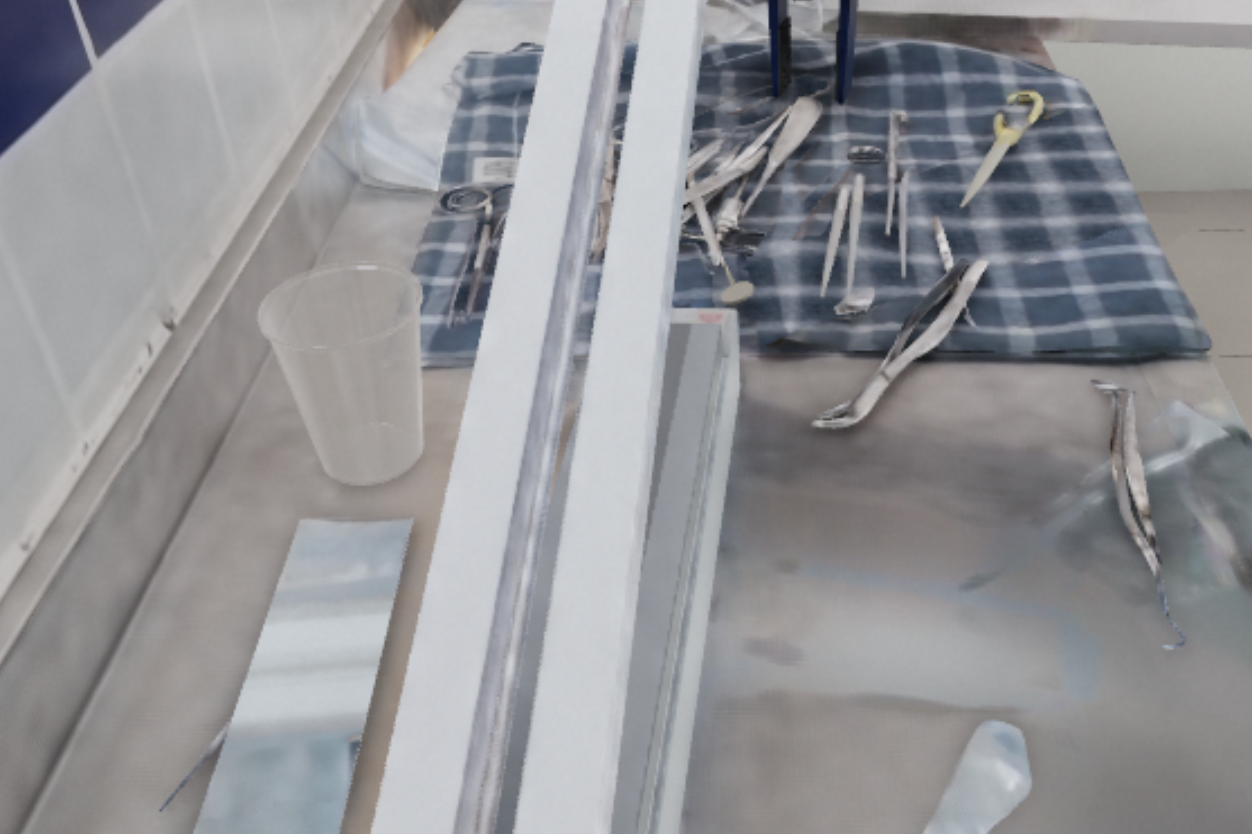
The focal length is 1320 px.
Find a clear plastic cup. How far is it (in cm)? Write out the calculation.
Location: (345, 394)
Edge pixels: (340, 263), (340, 480)
Apparent size = 480 − 263 = 217 px
Actual size ≈ 9.9 cm
Depth = focal length × actual size ÷ apparent size = 1320 × 9.9 ÷ 217 = 60.2 cm
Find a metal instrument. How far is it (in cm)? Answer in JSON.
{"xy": [1158, 583], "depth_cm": 53.9}
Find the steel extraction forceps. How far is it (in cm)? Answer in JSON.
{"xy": [859, 401], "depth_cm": 64.1}
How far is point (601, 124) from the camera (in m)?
0.448
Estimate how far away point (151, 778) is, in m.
0.475
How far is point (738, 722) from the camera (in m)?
0.489
